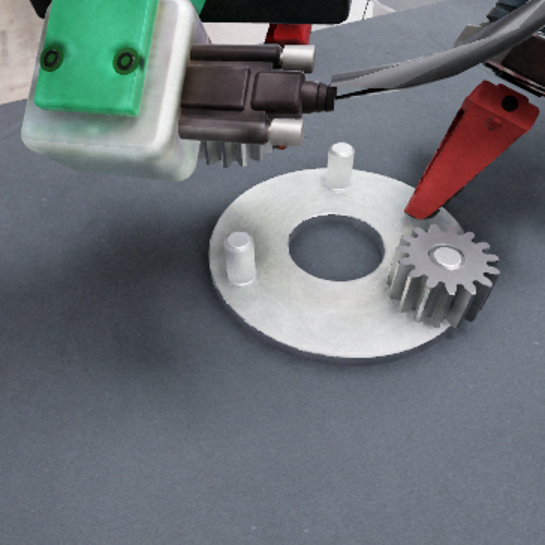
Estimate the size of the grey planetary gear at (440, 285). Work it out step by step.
Real size ≈ 4.6 cm
Opposite edges: (431, 324), (455, 227)
Apparent size = sqrt((455 - 431)^2 + (324 - 227)^2) = 100 px
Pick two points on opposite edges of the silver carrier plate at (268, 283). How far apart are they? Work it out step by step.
Real size ≈ 13.5 cm
Opposite edges: (238, 197), (444, 336)
Apparent size = sqrt((444 - 238)^2 + (336 - 197)^2) = 249 px
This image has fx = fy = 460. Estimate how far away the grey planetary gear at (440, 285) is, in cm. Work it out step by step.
Distance from the camera = focal length * real size / apparent size = 460 * 4.6 / 100 = 21.2 cm
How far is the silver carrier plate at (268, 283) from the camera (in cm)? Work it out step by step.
Distance from the camera = focal length * real size / apparent size = 460 * 13.5 / 249 = 24.9 cm
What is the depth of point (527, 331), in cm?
21.2
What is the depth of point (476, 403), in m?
0.192
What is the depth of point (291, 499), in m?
0.174
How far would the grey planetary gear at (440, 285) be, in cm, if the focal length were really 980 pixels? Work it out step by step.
Distance from the camera = focal length * real size / apparent size = 980 * 4.6 / 100 = 45.1 cm
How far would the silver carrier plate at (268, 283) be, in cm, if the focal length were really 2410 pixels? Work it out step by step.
Distance from the camera = focal length * real size / apparent size = 2410 * 13.5 / 249 = 130.7 cm
